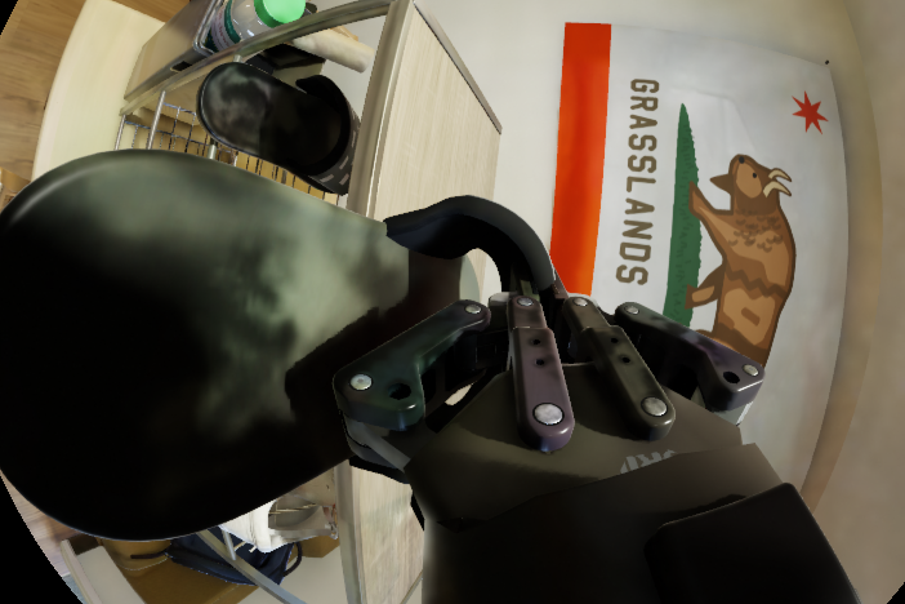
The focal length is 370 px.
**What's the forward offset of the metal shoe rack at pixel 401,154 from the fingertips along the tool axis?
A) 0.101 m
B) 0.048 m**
A)

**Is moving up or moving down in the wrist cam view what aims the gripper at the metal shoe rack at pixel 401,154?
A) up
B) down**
A)

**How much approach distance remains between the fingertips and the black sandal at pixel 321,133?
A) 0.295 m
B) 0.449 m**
A)

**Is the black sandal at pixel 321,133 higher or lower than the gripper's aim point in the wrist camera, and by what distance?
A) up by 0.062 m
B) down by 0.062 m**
A)

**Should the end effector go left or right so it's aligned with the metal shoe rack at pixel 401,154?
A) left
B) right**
A)

